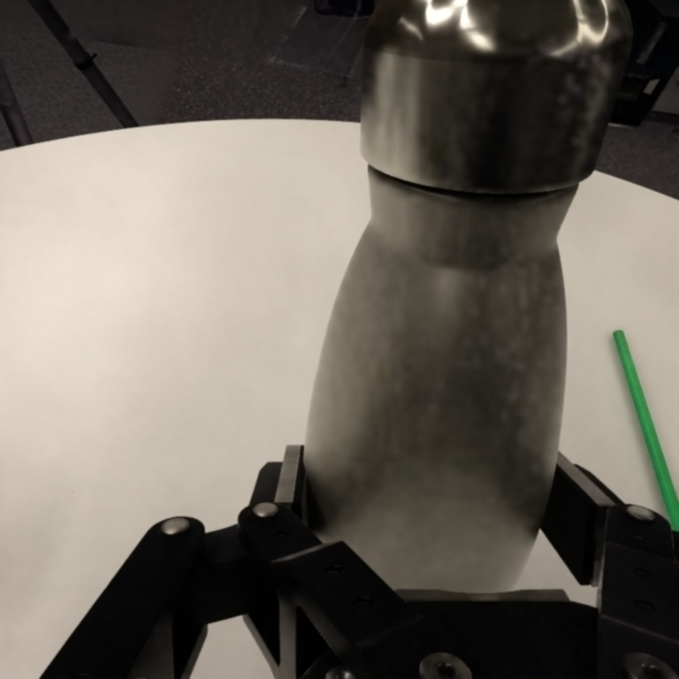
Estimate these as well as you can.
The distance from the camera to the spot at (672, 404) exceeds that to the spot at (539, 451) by 26 centimetres.
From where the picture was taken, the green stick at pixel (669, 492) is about 31 centimetres away.
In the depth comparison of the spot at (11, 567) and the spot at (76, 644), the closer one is the spot at (76, 644).
